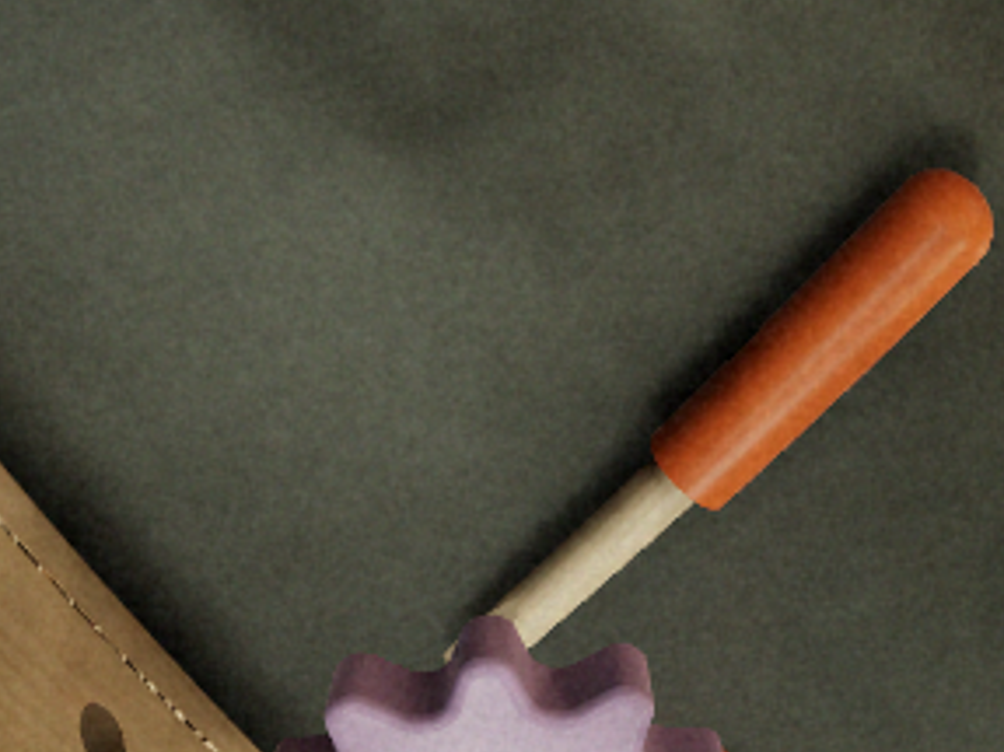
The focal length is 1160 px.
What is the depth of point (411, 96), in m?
0.19
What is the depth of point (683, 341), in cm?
22.2
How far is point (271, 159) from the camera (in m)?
0.19
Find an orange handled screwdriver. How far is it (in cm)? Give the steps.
Position in the image: (683, 445)
Edge pixels: (708, 378), (781, 450)
Apparent span = √((781 - 708)² + (450 - 378)²) = 103 px
Actual span ≈ 2.0 cm
Distance = focal length × actual span / apparent span = 1160 × 2.0 / 103 = 22.5 cm
